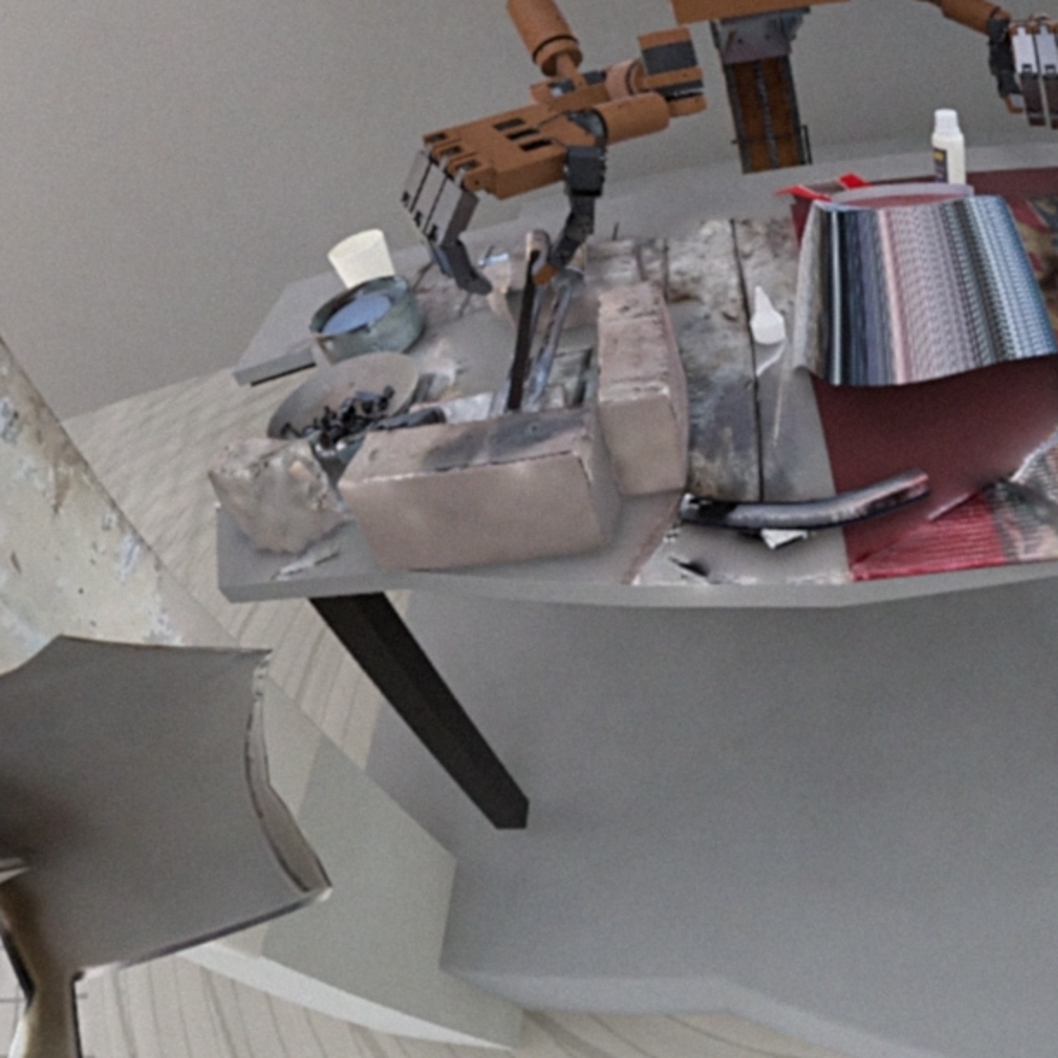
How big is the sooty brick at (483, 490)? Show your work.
Actual span ~ 23.6 cm
Endpoints: (350, 509), (611, 473)
Span in the image = sqrt((611 - 350)**2 + (509 - 473)**2) = 263 px
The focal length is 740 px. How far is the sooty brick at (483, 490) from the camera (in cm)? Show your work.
Distance = focal length * actual span / span in the image = 740 * 23.6 / 263 = 66.4 cm
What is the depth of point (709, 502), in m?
0.612
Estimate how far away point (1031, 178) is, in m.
0.907
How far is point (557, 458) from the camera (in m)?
0.581
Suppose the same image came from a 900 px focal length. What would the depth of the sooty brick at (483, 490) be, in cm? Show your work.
Distance = focal length * actual span / span in the image = 900 * 23.6 / 263 = 80.8 cm
